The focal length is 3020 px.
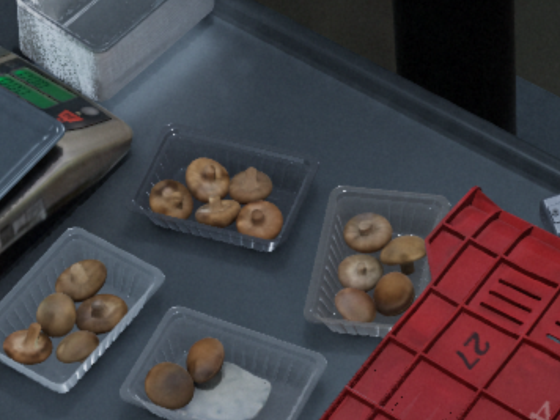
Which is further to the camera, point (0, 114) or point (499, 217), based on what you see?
point (0, 114)

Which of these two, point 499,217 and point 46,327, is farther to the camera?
point 46,327

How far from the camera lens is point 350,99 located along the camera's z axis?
120.91 inches

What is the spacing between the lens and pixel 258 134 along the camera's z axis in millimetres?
3051

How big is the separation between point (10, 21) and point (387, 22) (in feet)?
3.533

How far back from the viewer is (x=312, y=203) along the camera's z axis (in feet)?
9.809

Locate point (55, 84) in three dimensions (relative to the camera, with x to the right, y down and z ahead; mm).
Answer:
(-228, -128, 3071)

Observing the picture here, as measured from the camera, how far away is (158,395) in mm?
2820

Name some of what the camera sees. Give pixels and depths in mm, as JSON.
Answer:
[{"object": "clear tray", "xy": [288, 395], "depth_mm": 2845}, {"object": "brown mushroom", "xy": [224, 217], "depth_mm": 2945}]

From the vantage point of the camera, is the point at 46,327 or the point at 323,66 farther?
the point at 323,66

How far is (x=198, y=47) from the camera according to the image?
3.131 m

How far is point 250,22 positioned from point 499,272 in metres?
0.772

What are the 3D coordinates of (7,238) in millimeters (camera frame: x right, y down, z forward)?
(-264, 27, 2924)

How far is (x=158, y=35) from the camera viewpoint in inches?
120.74

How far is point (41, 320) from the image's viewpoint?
290.0 centimetres

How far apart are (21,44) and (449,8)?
442 mm

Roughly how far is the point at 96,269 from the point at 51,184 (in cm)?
9.8

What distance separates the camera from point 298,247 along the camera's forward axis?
2.956m
